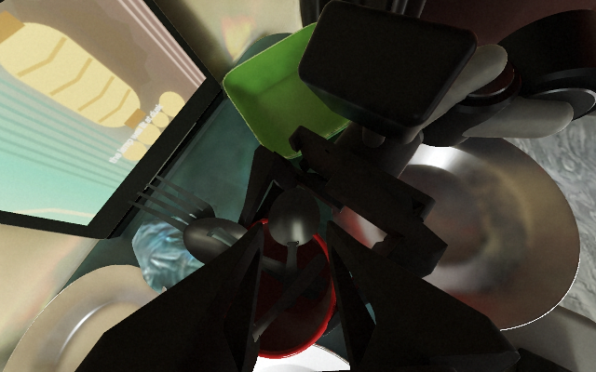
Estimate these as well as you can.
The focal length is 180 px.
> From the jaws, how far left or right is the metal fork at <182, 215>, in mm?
73 millimetres to the left.
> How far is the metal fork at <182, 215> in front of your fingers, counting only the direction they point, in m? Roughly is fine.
Roughly 0.01 metres.
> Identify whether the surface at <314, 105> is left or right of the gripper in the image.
Right.
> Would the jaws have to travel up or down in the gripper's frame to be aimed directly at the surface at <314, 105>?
Up.
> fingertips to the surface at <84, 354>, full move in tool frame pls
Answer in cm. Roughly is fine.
25 centimetres to the left, then 20 centimetres down, then 2 centimetres forward.
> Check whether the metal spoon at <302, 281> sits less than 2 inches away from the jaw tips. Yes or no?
No.
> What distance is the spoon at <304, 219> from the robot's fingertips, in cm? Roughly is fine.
Roughly 2 centimetres.
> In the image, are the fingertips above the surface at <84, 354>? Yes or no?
Yes.
